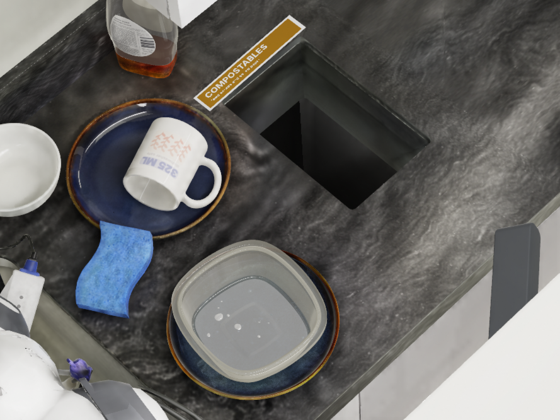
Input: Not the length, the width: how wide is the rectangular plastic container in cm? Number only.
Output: 17
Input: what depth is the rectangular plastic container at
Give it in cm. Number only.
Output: 259
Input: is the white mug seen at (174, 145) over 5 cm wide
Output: Yes.
